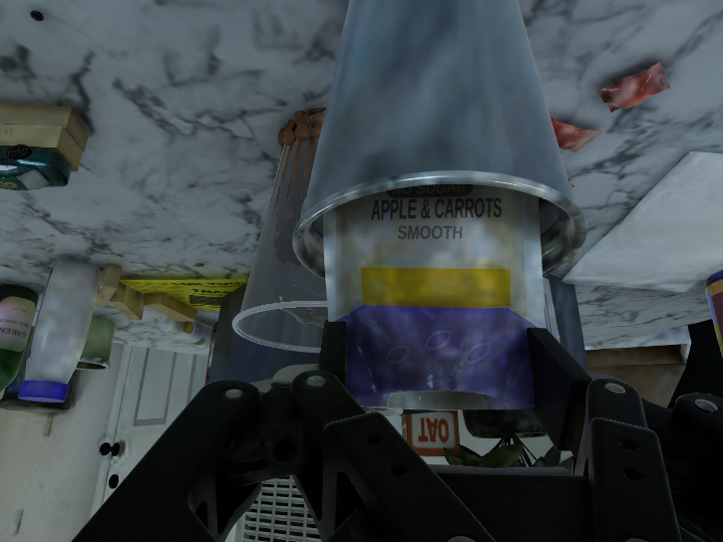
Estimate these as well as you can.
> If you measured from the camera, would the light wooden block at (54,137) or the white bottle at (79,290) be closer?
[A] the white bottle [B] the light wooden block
[B]
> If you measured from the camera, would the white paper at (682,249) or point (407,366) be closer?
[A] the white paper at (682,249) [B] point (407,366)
[B]
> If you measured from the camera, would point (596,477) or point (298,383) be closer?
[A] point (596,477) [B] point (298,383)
[A]
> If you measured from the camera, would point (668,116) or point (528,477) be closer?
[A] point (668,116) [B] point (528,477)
[B]
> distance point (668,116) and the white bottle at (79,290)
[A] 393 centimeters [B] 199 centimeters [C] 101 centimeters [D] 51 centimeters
[D]
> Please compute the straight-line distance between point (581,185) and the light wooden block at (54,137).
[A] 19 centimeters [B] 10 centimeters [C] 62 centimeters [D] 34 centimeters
[D]
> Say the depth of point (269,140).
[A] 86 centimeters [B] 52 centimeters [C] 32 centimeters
[C]
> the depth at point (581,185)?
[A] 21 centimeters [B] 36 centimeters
[B]
